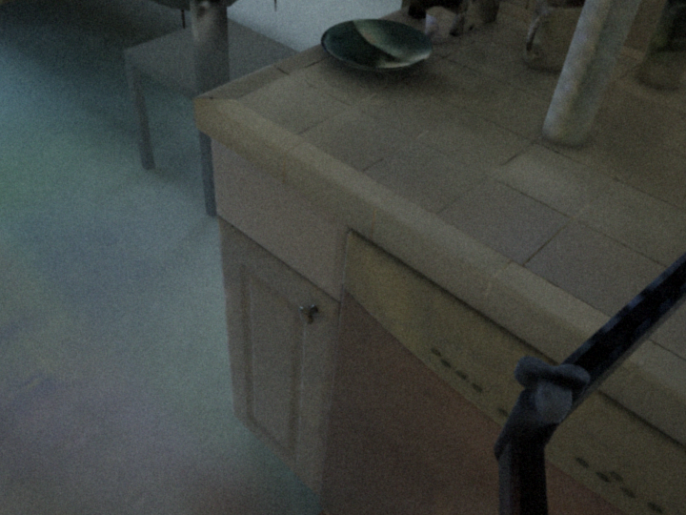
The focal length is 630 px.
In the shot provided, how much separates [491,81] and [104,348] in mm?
1232

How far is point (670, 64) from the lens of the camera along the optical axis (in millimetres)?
976

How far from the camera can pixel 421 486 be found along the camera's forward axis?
3.175ft

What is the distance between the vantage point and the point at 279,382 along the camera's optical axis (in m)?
1.18

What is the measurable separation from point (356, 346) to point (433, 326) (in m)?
0.18

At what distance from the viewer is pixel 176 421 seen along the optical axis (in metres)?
1.53

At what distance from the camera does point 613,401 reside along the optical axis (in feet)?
2.09

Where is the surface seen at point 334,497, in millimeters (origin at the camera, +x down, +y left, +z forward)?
(466, 17, 1219)

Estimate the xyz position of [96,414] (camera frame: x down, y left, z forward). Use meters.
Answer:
(0.392, 0.616, 1.526)

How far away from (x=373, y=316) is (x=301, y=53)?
17.84 inches

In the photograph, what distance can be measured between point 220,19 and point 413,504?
4.352 feet

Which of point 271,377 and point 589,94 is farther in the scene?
point 271,377

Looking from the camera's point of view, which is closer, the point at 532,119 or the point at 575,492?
the point at 575,492

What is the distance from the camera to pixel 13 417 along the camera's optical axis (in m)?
1.50

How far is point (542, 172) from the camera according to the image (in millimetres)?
817

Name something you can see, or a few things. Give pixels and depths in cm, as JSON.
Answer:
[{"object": "long pale cylinder", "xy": [565, 124], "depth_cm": 84.4}, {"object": "clear glass", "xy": [672, 29], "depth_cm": 94.7}, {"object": "dark green dish", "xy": [373, 52], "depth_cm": 102.5}]

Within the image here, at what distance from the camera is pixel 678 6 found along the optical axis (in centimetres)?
92.8

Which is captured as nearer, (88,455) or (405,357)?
(405,357)
